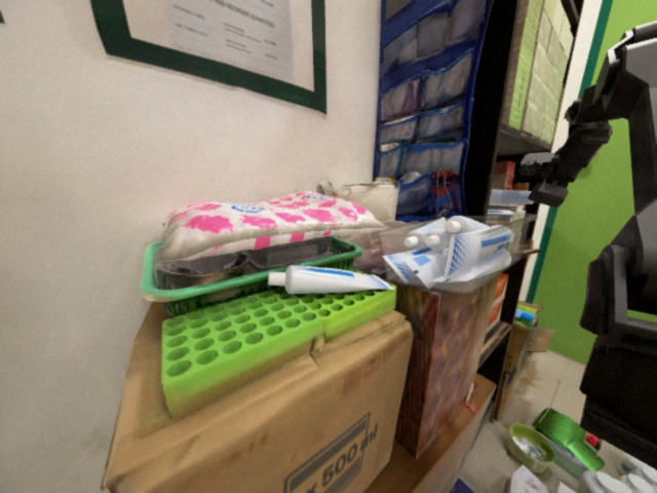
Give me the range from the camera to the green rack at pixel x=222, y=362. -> about 17.5 centimetres
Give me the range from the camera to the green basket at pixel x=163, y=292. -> about 22.1 centimetres
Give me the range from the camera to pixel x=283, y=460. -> about 19.9 centimetres
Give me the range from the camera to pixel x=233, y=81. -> about 40.3 centimetres
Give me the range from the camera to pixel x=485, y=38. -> about 42.3 centimetres
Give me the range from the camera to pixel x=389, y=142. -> about 60.7 centimetres
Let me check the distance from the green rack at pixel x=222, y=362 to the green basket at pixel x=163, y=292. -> about 10.5 centimetres
